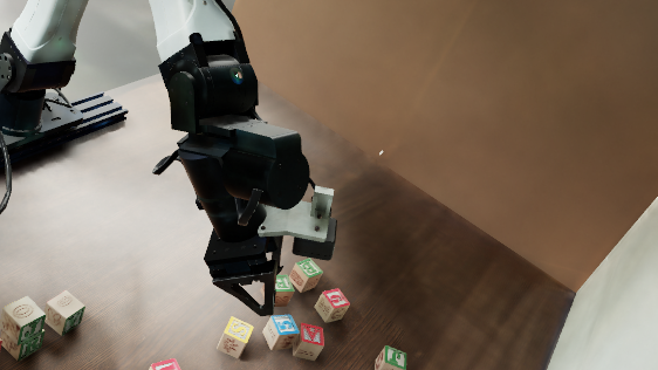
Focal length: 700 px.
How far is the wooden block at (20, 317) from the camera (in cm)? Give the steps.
Physical size: about 4.4 cm
Edge pixels: (8, 304), (36, 335)
Size in pixels = sqrt((36 - 8)^2 + (335 - 304)^2) = 42 px
Depth = focal length * physical size / size in pixels = 700 * 4.4 / 42 = 73.3 cm
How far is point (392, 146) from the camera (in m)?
1.295
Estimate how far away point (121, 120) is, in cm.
111.0
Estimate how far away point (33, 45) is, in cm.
81.9
